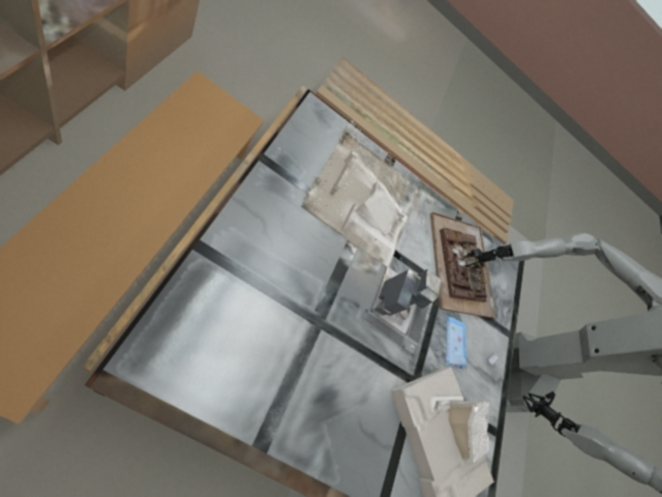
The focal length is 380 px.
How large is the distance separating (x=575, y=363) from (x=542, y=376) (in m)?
0.414

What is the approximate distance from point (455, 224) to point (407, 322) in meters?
0.833

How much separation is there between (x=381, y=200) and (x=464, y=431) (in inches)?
48.65

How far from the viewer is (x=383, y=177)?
2.333 m

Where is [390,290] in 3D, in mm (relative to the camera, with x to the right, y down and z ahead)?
(298, 210, 1919)

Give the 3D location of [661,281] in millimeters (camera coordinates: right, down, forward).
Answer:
(1621, 160, 1882)

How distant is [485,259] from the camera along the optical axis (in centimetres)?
221.7

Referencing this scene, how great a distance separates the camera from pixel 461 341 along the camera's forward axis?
2.141 meters

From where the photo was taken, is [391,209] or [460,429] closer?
[460,429]

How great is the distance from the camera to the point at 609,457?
5.456 feet

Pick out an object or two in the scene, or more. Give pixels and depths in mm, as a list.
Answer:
- building model (393, 294): 1862 mm
- brown architectural model (460, 275): 2286 mm
- light blue towel (458, 348): 2106 mm
- beige architectural model (456, 452): 1782 mm

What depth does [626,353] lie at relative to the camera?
1811 millimetres

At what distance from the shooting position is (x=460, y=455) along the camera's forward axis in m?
1.788

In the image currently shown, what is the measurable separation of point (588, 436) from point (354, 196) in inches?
62.54

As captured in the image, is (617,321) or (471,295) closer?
(617,321)

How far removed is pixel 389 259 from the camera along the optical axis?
6.961 ft

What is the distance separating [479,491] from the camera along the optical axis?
176.5cm

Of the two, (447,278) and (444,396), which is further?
(447,278)
